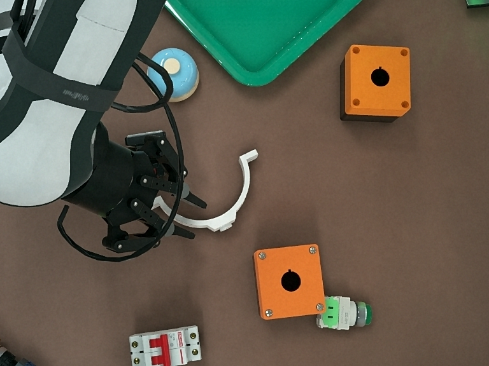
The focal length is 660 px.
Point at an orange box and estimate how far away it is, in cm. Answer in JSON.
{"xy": [284, 295], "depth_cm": 73.5}
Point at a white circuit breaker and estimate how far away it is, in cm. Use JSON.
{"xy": [183, 347], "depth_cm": 72.0}
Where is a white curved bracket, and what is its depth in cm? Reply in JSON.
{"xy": [224, 219], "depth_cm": 78.5}
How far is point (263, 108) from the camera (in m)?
0.84
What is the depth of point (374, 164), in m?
0.84
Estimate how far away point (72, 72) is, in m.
0.40
